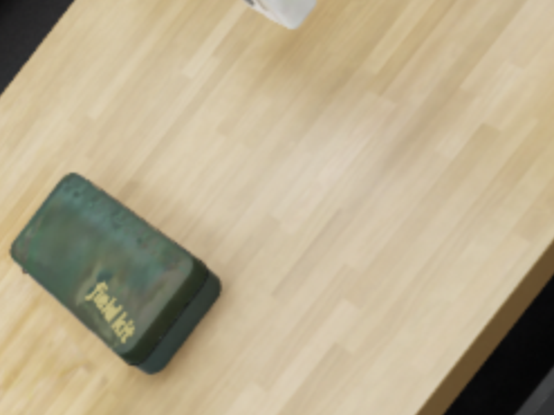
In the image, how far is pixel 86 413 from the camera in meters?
1.274

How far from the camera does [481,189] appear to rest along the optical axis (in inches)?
45.64

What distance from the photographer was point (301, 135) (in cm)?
131.9

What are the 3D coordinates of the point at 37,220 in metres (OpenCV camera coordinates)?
(-0.308, 0.016, 1.379)

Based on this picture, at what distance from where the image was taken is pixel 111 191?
144.0 cm

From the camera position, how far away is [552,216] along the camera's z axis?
110.4cm

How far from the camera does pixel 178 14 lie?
1.544 m

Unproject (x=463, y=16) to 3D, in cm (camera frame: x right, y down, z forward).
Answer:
(20.5, -21.2, 128.4)

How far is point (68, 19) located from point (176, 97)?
0.316 meters

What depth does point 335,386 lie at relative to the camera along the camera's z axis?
112.7 centimetres

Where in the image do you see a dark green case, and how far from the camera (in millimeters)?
[117, 272], 1261 millimeters

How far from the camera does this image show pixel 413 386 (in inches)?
42.70

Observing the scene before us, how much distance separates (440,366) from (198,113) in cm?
51.4
